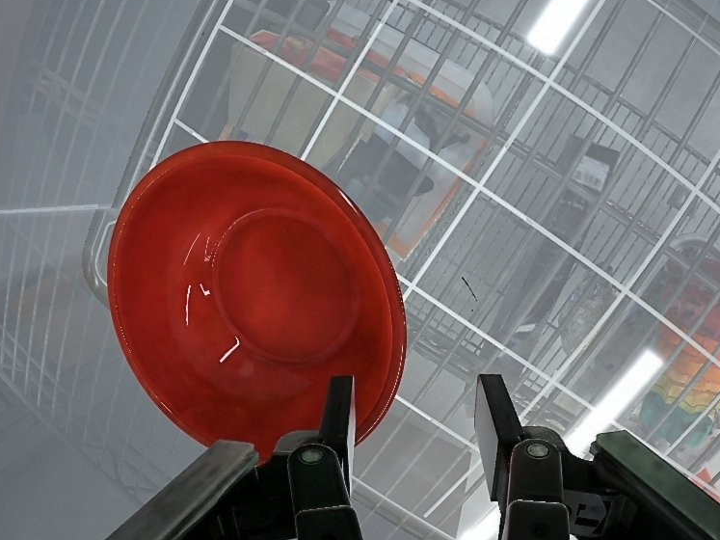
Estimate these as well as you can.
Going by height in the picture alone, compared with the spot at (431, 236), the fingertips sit lower.
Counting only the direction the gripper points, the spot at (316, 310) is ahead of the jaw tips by 11cm.
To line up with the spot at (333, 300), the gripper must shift left.
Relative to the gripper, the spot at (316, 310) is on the left.
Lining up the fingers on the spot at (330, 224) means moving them 4cm to the left and 3cm up.
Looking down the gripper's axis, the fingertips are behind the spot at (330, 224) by 10cm.
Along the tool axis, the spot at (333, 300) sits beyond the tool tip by 11cm.
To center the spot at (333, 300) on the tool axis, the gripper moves 4cm to the left and 1cm down.
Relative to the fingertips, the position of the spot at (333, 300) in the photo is higher.
